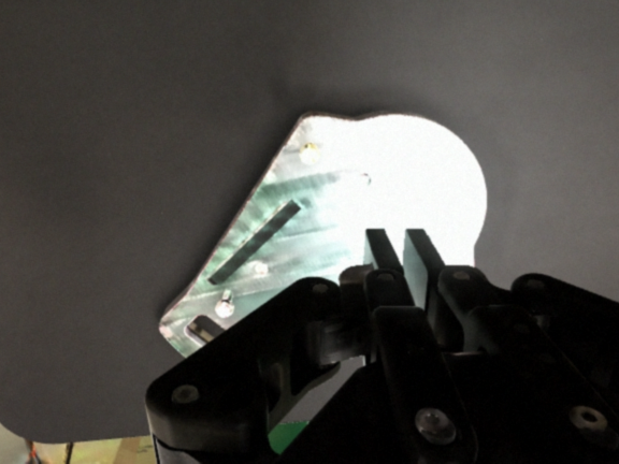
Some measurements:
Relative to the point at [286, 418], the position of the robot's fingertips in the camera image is higher.
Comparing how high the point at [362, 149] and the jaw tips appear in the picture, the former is higher.
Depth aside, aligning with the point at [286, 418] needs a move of 5.3 centimetres to the left and 26.4 centimetres down.
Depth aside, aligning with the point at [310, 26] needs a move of 3.0 centimetres to the left and 8.5 centimetres up.
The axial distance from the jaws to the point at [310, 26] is 17.7 centimetres.
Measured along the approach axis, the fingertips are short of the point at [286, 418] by 18.0 centimetres.
